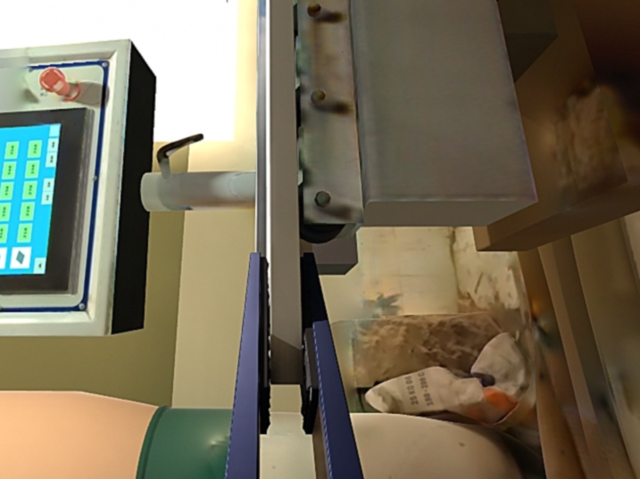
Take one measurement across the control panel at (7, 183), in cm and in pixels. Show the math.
Actual size ~ 44.2 cm
Edges: (2, 49), (13, 336)
Apparent size = sqrt((13 - 2)**2 + (336 - 49)**2) = 287 px
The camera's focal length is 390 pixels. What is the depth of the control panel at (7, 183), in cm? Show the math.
Distance from the camera = focal length * actual size / apparent size = 390 * 44.2 / 287 = 60.1 cm
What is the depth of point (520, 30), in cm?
46.1
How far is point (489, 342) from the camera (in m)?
1.550
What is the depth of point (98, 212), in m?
0.553
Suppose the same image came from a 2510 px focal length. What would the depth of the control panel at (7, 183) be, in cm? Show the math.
Distance from the camera = focal length * actual size / apparent size = 2510 * 44.2 / 287 = 386.6 cm
